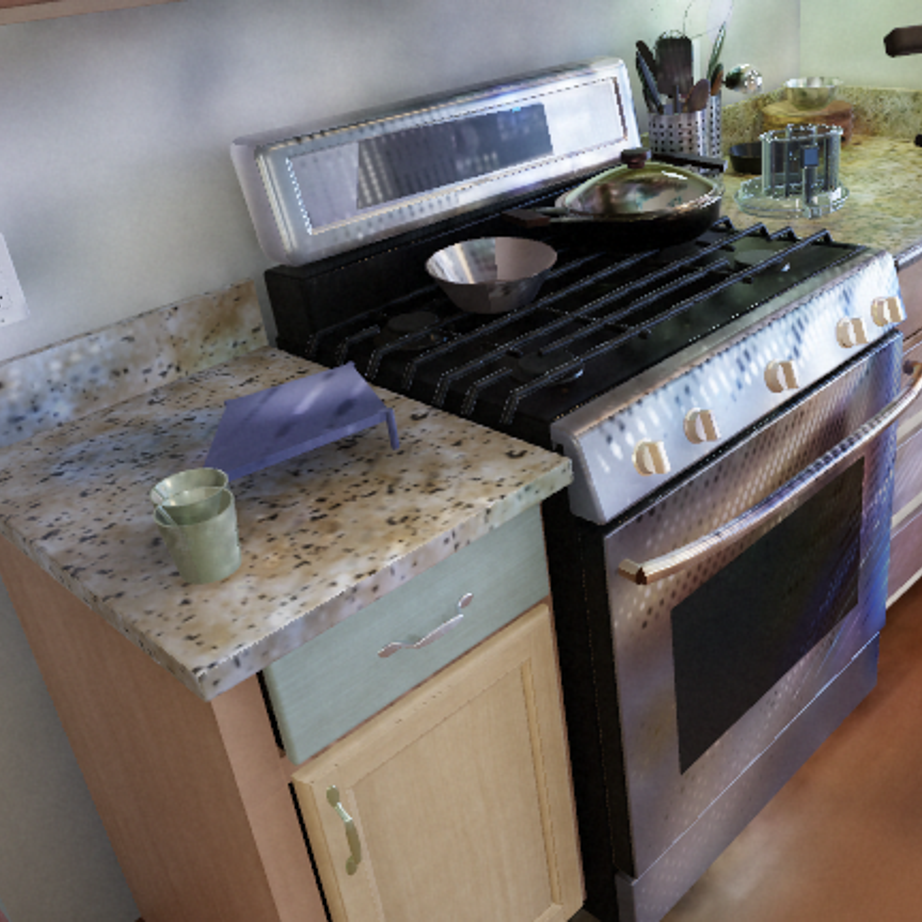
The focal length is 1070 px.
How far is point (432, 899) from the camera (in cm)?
132.6
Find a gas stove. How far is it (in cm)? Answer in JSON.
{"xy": [624, 336], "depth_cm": 138.2}
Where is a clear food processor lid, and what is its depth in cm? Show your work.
Location: (767, 191)
Endpoints: (791, 123), (791, 219)
Span in pixels = 219 - 123 = 96 px
Physical span ≈ 16.4 cm
Distance = focal length * physical span / span in pixels = 1070 * 16.4 / 96 = 182.8 cm
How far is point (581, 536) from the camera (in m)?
1.277
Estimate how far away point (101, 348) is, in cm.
142.7
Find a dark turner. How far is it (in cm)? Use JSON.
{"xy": [666, 48], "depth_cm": 192.7}
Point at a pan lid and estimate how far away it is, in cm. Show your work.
Location: (660, 182)
Endpoints: (583, 184), (723, 184)
Span in pixels = 723 - 583 = 140 px
Physical span ≈ 23.2 cm
Distance = focal length * physical span / span in pixels = 1070 * 23.2 / 140 = 177.3 cm
